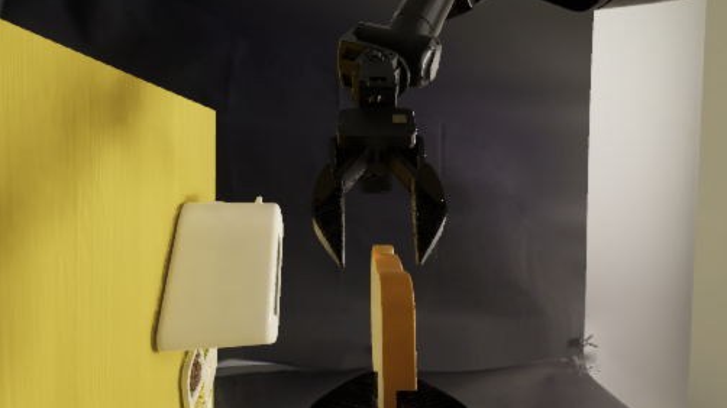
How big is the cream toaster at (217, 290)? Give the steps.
True size: about 21.8 cm
Edges: (215, 348), (222, 202)
Apparent size = sqrt((222 - 215)^2 + (348 - 202)^2) = 146 px
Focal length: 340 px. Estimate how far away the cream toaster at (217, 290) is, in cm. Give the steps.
Distance from the camera = focal length * true size / apparent size = 340 * 21.8 / 146 = 50.8 cm
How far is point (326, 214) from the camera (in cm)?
28.0
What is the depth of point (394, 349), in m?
0.151
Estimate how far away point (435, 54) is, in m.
0.467
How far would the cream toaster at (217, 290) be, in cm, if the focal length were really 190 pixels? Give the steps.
Distance from the camera = focal length * true size / apparent size = 190 * 21.8 / 146 = 28.4 cm
